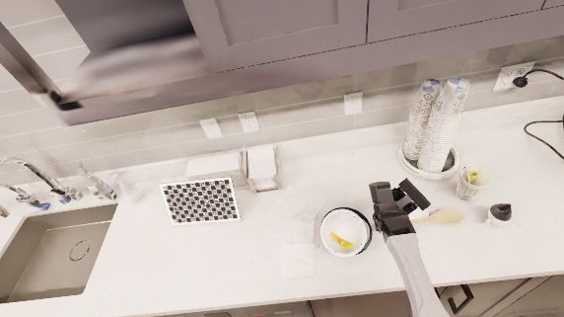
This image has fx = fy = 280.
If you measured the checkered board at pixel column 220, row 200 with a tape, what would you get along its longest side? Tell me briefly.
Maybe 305 mm.
